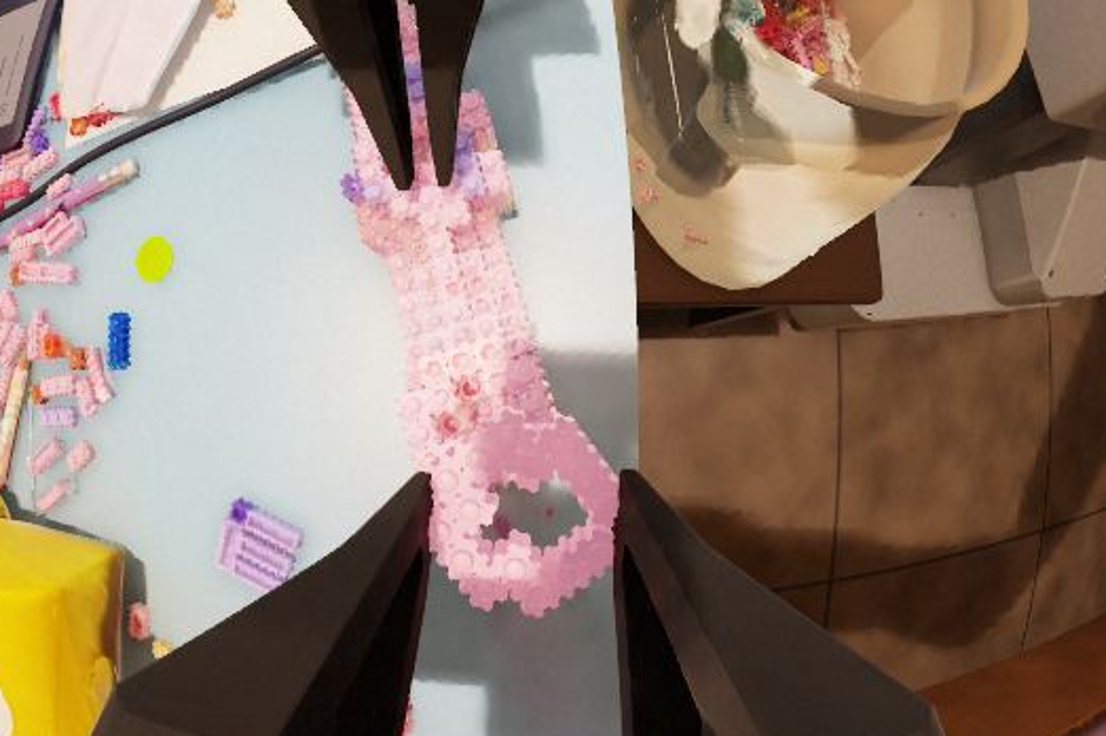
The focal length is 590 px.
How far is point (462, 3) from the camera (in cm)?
12.2
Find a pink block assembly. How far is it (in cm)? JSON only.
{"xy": [550, 449], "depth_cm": 11.0}
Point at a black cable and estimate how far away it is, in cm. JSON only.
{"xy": [273, 72], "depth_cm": 21.5}
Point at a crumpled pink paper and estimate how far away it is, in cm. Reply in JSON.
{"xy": [144, 5], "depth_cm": 21.5}
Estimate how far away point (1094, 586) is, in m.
0.816
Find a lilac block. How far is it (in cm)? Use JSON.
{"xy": [256, 572], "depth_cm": 19.9}
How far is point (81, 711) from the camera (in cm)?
15.3
